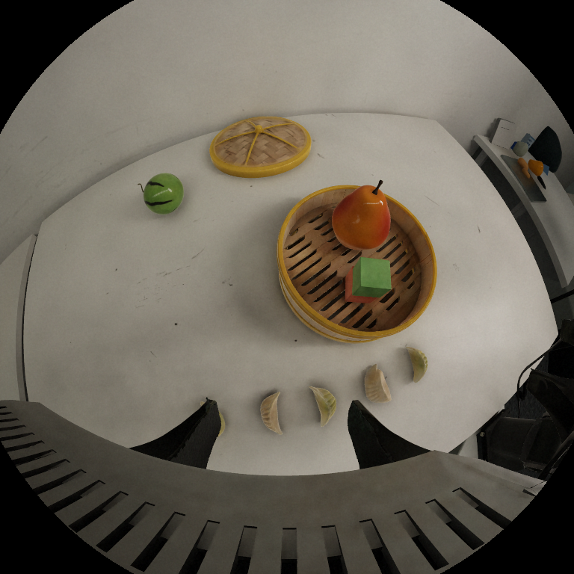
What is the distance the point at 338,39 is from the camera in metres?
0.26

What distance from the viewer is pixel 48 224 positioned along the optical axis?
0.38m

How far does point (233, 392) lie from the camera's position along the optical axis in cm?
27.1

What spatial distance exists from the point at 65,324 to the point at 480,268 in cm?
84.8

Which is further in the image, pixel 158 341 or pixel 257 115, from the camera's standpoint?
pixel 257 115

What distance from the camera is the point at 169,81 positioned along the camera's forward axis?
0.28m

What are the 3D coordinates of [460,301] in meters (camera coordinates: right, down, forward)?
(0.300, 0.025, 0.308)

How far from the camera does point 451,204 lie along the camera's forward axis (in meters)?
0.38

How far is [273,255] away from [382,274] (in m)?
0.17

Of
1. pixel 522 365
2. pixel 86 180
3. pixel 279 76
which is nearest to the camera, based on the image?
pixel 522 365

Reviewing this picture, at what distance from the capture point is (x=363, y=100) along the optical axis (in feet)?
1.45

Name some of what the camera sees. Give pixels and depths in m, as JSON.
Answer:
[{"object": "dark grey slab", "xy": [507, 161], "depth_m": 0.493}, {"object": "bamboo steamer lid", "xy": [259, 137], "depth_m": 0.381}, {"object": "orange pear", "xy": [353, 226], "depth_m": 0.254}, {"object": "green toy watermelon", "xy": [157, 193], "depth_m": 0.298}, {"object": "orange cube", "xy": [369, 300], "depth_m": 0.270}]

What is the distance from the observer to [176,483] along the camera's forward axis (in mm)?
15

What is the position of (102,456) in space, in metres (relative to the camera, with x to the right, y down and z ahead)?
(-0.022, 0.020, 0.015)

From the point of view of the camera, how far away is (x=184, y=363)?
28.2cm

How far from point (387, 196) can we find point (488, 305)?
0.29 meters

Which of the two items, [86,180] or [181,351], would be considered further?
[86,180]
